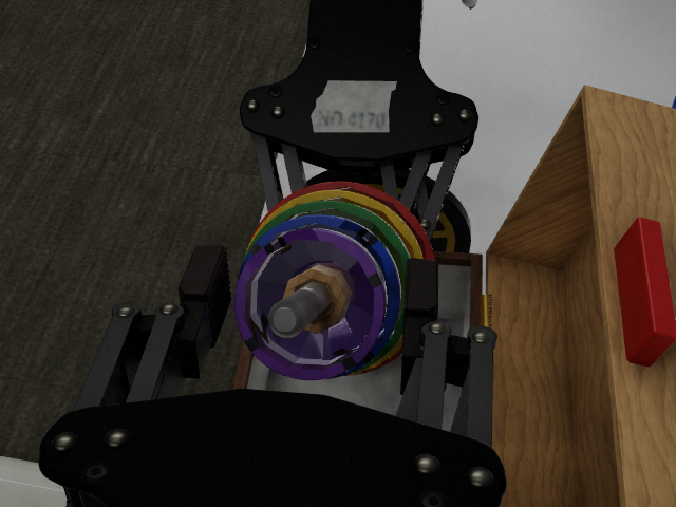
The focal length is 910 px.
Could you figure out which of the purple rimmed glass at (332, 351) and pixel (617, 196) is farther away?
Pixel (617, 196)
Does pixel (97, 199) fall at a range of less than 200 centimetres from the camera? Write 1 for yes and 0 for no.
1
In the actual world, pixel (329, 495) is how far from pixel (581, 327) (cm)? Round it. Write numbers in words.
Twenty-four centimetres
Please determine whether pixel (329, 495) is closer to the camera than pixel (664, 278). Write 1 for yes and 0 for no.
1
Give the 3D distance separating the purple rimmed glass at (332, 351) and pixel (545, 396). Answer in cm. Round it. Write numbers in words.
Sixteen centimetres
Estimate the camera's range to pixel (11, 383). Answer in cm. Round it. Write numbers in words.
One hundred forty-three centimetres
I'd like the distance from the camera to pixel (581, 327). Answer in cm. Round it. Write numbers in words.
Thirty-eight centimetres
